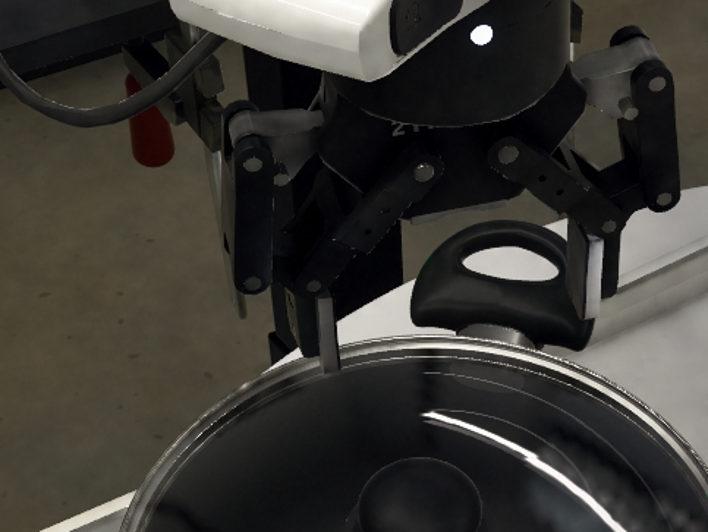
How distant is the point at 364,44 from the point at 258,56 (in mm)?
630

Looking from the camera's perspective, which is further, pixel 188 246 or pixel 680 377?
pixel 188 246

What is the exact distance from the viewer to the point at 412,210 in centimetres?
58.5

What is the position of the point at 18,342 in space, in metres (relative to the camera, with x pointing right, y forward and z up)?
(-0.350, 1.946, -0.079)

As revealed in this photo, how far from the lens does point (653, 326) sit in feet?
3.140

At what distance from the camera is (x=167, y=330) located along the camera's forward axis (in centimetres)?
194.9

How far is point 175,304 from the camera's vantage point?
6.483ft

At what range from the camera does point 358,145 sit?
0.563 m

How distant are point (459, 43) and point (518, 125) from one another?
0.064m

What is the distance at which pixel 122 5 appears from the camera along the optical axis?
3.000 ft

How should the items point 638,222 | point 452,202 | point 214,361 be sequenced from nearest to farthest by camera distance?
point 452,202
point 638,222
point 214,361

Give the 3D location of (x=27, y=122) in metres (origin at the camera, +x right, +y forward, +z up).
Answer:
(-0.384, 2.197, 0.169)

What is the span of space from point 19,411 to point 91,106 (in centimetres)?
47.4

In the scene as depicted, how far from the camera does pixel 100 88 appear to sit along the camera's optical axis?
7.334 ft

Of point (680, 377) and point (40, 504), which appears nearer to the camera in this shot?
point (680, 377)

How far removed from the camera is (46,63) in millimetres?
912

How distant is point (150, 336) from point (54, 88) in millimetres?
435

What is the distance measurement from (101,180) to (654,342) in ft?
4.120

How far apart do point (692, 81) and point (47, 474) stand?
89.3 cm

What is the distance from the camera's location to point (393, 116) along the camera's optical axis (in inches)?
21.11

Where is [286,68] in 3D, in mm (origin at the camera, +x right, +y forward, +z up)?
(-38, 1058, 112)

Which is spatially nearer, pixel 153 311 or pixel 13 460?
pixel 13 460

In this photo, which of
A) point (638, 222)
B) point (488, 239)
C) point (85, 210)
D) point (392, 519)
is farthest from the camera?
point (85, 210)
